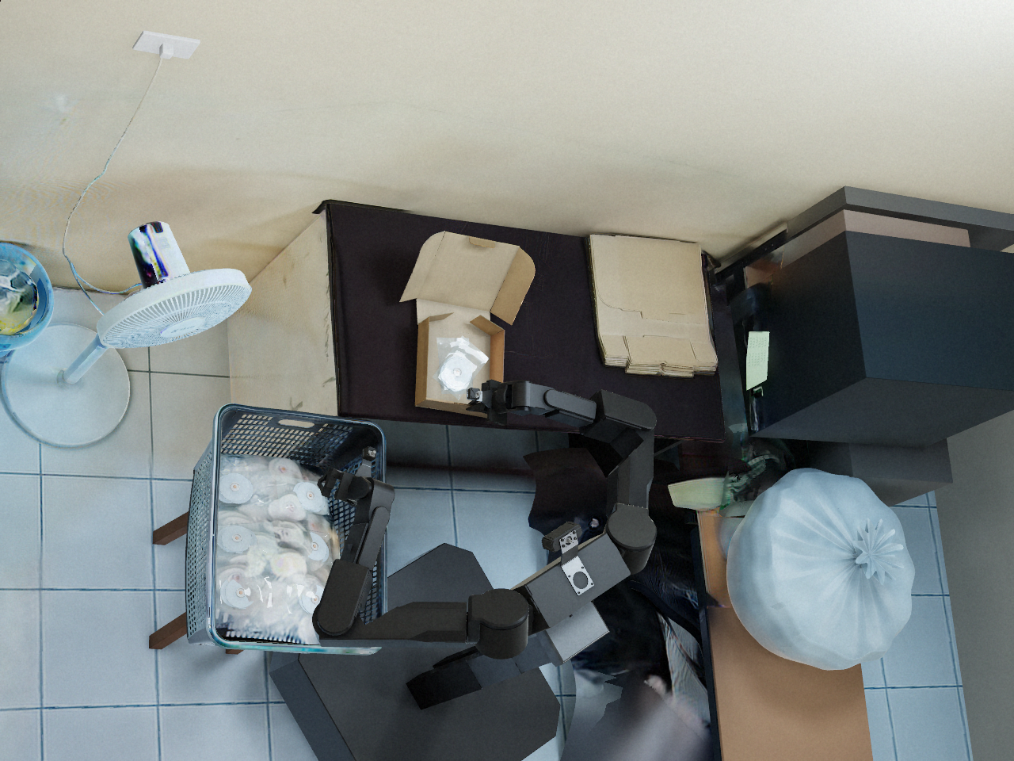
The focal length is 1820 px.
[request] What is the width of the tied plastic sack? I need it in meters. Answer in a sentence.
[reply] The real width of the tied plastic sack is roughly 0.51 m.
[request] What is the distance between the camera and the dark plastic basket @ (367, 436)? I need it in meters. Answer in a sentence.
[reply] The dark plastic basket @ (367, 436) is at a depth of 4.43 m.
